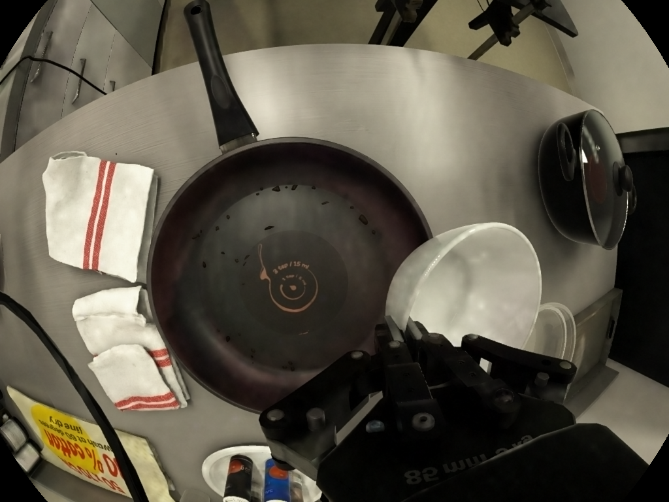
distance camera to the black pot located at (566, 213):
30.4 centimetres
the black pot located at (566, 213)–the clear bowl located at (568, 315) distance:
17.4 centimetres
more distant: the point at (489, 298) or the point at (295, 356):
the point at (295, 356)
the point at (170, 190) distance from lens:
26.8 centimetres
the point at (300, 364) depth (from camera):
31.7 centimetres
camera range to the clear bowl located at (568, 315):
31.6 centimetres
